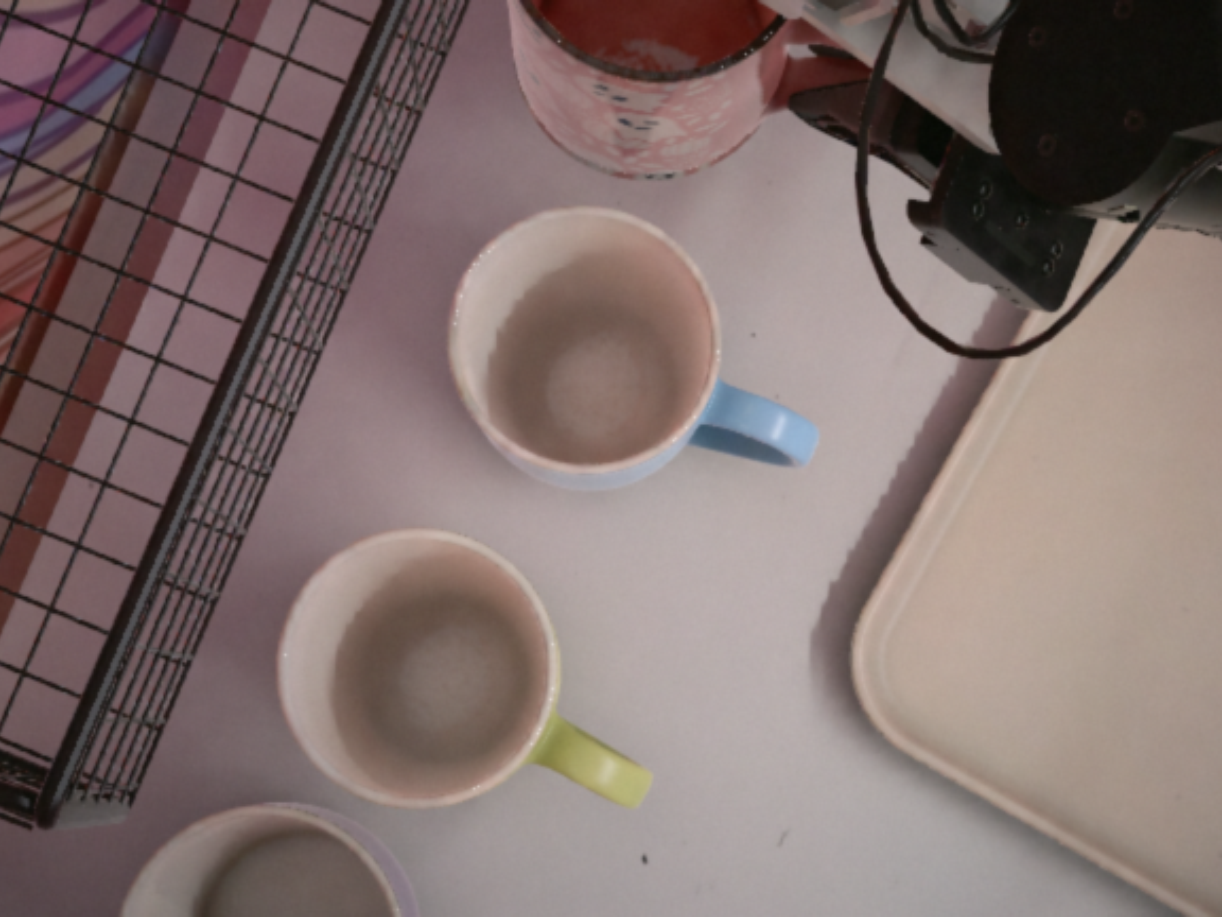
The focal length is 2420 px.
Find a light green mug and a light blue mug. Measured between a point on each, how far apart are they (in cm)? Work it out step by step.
Light green mug: pixel (435, 650), depth ≈ 81.1 cm
Light blue mug: pixel (605, 395), depth ≈ 82.3 cm
Gap in the image plane ≈ 10.2 cm
Depth gap = 82.3 − 81.1 = 1.2 cm
Straight-line distance = √(gap in the image plane² + depth gap²) = √(10.2² + 1.2²) = 10.3 cm
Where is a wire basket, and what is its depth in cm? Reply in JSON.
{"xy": [75, 811], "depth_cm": 38.1}
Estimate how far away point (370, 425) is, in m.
0.828
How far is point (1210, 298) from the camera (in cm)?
83.6
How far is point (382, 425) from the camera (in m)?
0.828
